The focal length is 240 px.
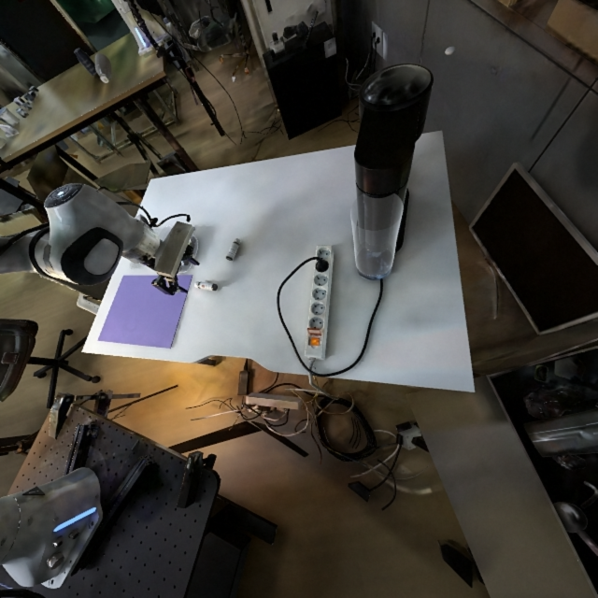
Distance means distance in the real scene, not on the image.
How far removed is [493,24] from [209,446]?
7.425 ft

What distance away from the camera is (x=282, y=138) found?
212.0 centimetres

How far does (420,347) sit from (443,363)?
0.06 meters

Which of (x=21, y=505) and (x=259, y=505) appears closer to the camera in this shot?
(x=21, y=505)

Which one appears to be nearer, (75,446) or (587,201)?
(75,446)

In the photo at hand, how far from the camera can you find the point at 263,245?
81.4 centimetres

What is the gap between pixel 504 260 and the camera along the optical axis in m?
1.13

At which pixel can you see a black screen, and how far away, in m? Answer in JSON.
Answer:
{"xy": [551, 255], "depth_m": 0.906}

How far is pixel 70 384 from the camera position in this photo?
5.870ft

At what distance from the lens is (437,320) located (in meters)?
0.59

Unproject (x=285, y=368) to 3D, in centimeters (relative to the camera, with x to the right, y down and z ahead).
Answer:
(-3.6, 18.7, 64.9)

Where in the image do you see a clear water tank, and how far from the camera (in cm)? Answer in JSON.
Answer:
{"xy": [368, 253], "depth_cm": 54.3}

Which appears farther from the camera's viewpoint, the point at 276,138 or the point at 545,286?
the point at 276,138

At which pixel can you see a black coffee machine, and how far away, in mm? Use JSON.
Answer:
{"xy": [382, 132], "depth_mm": 457}

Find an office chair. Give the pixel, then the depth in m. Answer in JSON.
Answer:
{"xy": [20, 334], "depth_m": 1.340}

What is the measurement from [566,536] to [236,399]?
4.288ft

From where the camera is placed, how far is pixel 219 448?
1.34 meters

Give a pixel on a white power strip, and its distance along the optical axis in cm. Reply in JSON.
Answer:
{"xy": [314, 318], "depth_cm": 64.2}

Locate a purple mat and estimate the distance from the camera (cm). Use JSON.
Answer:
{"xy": [136, 298], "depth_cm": 88.1}

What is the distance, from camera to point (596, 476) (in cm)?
68.8

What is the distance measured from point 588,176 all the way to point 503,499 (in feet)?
3.27

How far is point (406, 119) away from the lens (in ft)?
1.48

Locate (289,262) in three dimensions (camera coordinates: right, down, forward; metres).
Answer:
(-0.031, -0.117, 0.764)
